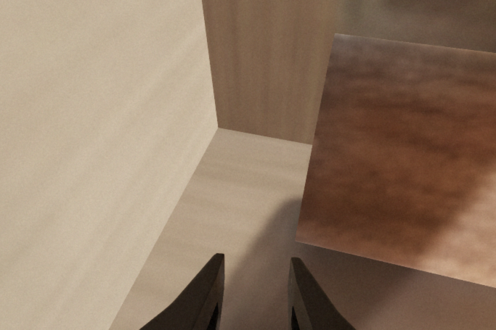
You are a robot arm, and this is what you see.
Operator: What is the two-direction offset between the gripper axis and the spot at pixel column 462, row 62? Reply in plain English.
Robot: Correction is 7.7 centimetres to the right and 6.2 centimetres up.
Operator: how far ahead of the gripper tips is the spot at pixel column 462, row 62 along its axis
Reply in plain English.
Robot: Something like 4.6 centimetres.
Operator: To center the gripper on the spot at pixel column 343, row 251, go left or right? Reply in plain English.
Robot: Right, judging by the image.
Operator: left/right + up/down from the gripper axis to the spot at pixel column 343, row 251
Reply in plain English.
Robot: To line the gripper up with the spot at pixel column 343, row 251 in its own frame, it should move 3.8 centimetres to the right and 2.0 centimetres down.
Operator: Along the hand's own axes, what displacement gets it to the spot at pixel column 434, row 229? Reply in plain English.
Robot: Head 6.4 centimetres to the right, 0.8 centimetres up and 1.3 centimetres forward.
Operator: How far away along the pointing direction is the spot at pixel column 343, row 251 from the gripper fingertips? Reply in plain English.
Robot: 3.2 centimetres forward.
